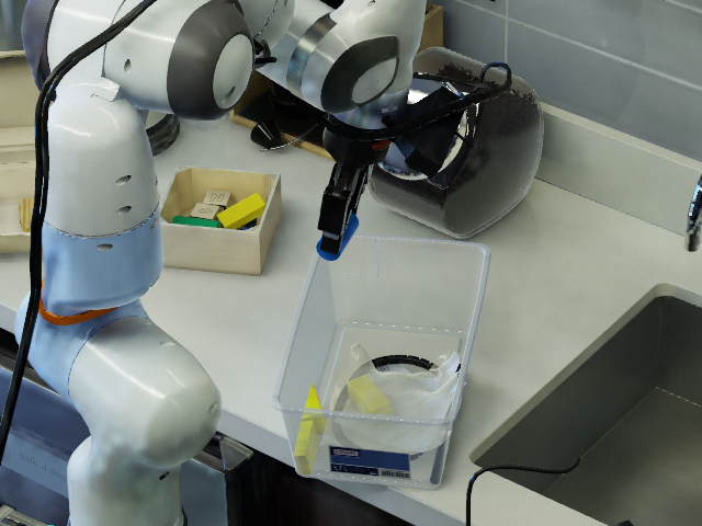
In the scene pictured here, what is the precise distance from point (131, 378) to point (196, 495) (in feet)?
2.082

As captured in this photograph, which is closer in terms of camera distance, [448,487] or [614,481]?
[448,487]

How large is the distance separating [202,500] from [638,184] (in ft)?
2.204

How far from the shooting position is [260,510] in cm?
322.5

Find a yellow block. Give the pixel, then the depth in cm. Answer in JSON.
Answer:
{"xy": [235, 215], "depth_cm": 339.7}

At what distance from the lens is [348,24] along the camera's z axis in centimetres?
285.9

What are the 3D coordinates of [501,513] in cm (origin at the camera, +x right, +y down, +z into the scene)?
(16.1, 26.7, 300.2)

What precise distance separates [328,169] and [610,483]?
0.561 metres

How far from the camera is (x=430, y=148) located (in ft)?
9.745

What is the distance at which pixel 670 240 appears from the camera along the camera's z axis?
11.174 feet

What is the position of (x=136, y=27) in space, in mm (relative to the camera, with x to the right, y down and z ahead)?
(-189, -207, 2480)

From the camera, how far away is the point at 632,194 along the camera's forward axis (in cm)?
343.3

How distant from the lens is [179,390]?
8.445 ft

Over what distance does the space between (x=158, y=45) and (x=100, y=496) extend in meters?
0.476

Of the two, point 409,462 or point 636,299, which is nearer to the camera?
point 409,462

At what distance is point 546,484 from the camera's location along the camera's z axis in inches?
128.98

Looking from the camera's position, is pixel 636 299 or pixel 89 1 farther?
pixel 636 299

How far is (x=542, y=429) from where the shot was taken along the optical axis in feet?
10.543
